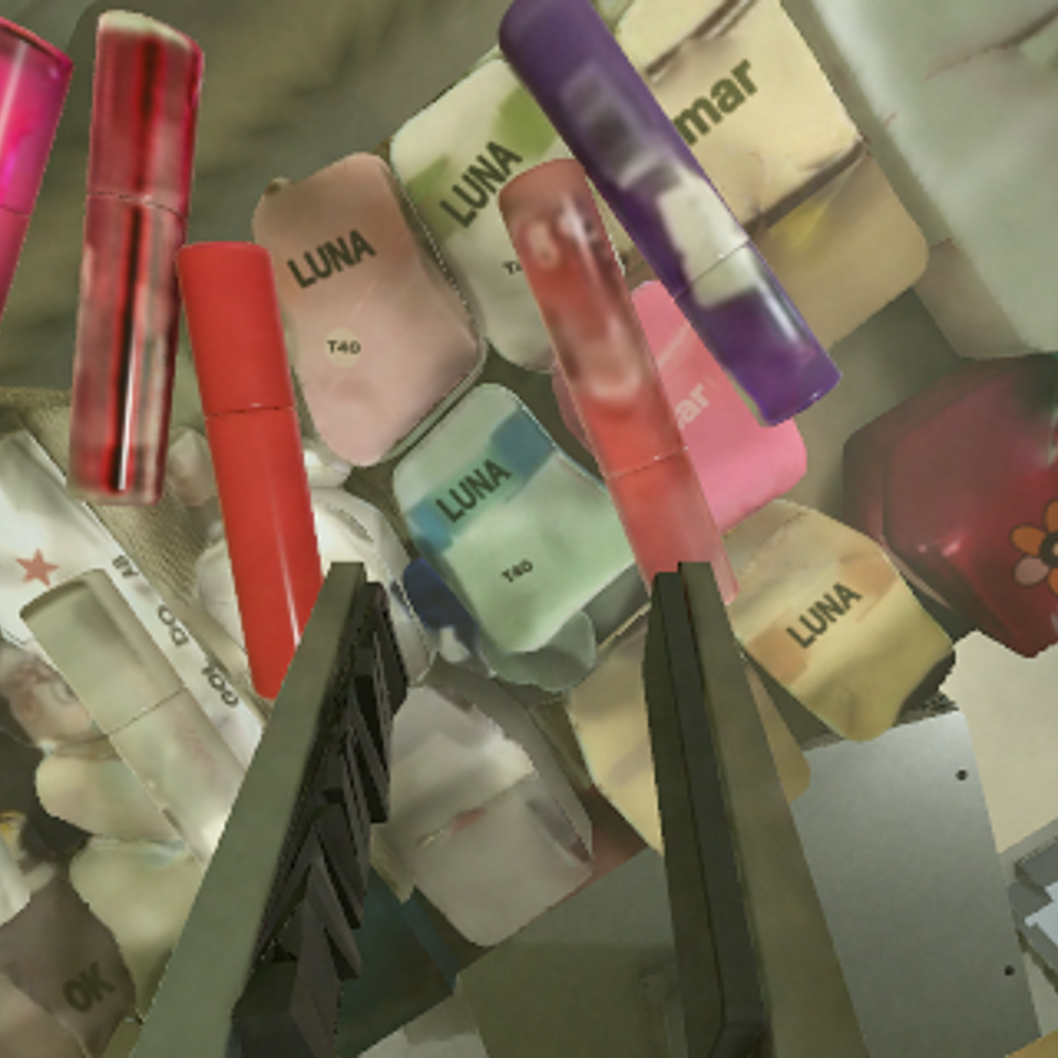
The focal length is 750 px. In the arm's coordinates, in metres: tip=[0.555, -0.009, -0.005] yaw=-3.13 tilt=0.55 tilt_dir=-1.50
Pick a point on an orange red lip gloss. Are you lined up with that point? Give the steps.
Orange red lip gloss: pixel (252, 504)
Where the gripper would land: (543, 542)
Gap right in the picture ≈ -0.054 m
Gap up in the picture ≈ 0.010 m
Picture right, in the arm's axes = (cos(yaw), sin(yaw)) = (cos(-3.13), sin(-3.13)) = (-1.000, -0.012)
Picture up, in the arm's axes = (-sin(yaw), cos(yaw)) = (0.012, -1.000)
Move = gap right · picture right + gap up · picture up = -0.054 · (-1.000, -0.012) + 0.010 · (0.012, -1.000) = (0.054, -0.009) m
Target = tip + move = (0.555, -0.009) + (0.054, -0.009) = (0.609, -0.018) m
Distance to move = √(0.054² + (-0.009)²) = 0.055 m
Lined up (within 0.02 m)? 0.055 ≥ 0.02, so no
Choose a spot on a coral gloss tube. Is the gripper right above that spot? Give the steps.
Coral gloss tube: pixel (563, 249)
Where the gripper would land: (543, 542)
Gap right in the picture ≈ 0.004 m
Gap up in the picture ≈ 0.055 m
Picture right, in the arm's axes = (cos(yaw), sin(yaw)) = (cos(-3.13), sin(-3.13)) = (-1.000, -0.012)
Picture up, in the arm's axes = (-sin(yaw), cos(yaw)) = (0.012, -1.000)
Move = gap right · picture right + gap up · picture up = 0.004 · (-1.000, -0.012) + 0.055 · (0.012, -1.000) = (-0.003, -0.055) m
Target = tip + move = (0.555, -0.009) + (-0.003, -0.055) = (0.552, -0.064) m
Distance to move = √((-0.003)² + (-0.055)²) = 0.055 m
Lined up (within 0.02 m)? 0.055 ≥ 0.02, so no
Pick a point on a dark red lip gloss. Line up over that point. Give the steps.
Dark red lip gloss: pixel (147, 322)
Where the gripper would land: (543, 542)
Gap right in the picture ≈ -0.073 m
Gap up in the picture ≈ 0.043 m
Picture right, in the arm's axes = (cos(yaw), sin(yaw)) = (cos(-3.13), sin(-3.13)) = (-1.000, -0.012)
Picture up, in the arm's axes = (-sin(yaw), cos(yaw)) = (0.012, -1.000)
Move = gap right · picture right + gap up · picture up = -0.073 · (-1.000, -0.012) + 0.043 · (0.012, -1.000) = (0.074, -0.042) m
Target = tip + move = (0.555, -0.009) + (0.074, -0.042) = (0.629, -0.051) m
Distance to move = √(0.074² + (-0.042)²) = 0.085 m
Lined up before the move (within 0.02 m)? 0.085 ≥ 0.02, so no
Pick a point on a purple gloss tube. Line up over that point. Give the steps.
Purple gloss tube: pixel (540, 54)
Where the gripper would land: (543, 542)
Gap right in the picture ≈ 0.000 m
Gap up in the picture ≈ 0.087 m
Picture right, in the arm's axes = (cos(yaw), sin(yaw)) = (cos(-3.13), sin(-3.13)) = (-1.000, -0.012)
Picture up, in the arm's axes = (-sin(yaw), cos(yaw)) = (0.012, -1.000)
Move = gap right · picture right + gap up · picture up = 0.000 · (-1.000, -0.012) + 0.087 · (0.012, -1.000) = (0.001, -0.087) m
Target = tip + move = (0.555, -0.009) + (0.001, -0.087) = (0.556, -0.096) m
Distance to move = √(0.001² + (-0.087)²) = 0.087 m
Lined up before the move (within 0.02 m)? 0.087 ≥ 0.02, so no
